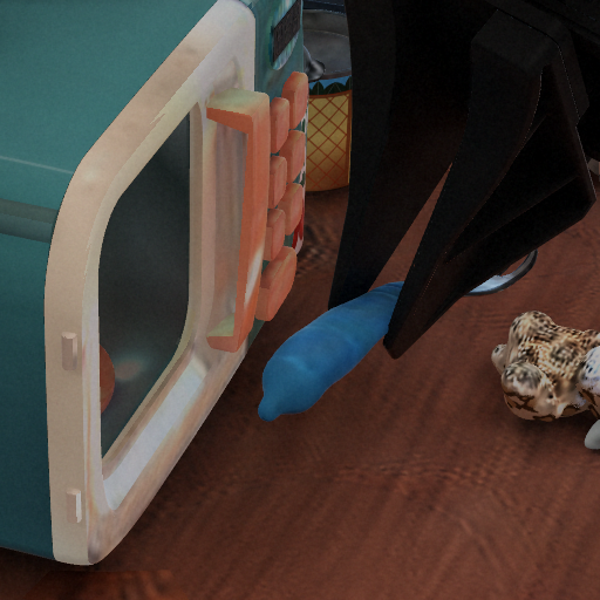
**Question:** The surface at column 547, row 438 — depth? Roughly is fine.
**Answer:** 31 inches

**Question:** I'm trying to figure out how much farther back the small spotted animal toy near column 550, row 369 is than the blue handled fork near column 342, row 348. Any idea? Roughly is fine.
**Answer:** 5 inches

**Question:** Compute the depth of the surface at column 307, row 181 in camera coordinates. Roughly is fine.
**Answer:** 37 inches

**Question:** In three-dimensional space, how far apart are the surface at column 307, row 181 and the blue handled fork near column 342, row 348? Roughly is fine.
**Answer:** 11 inches

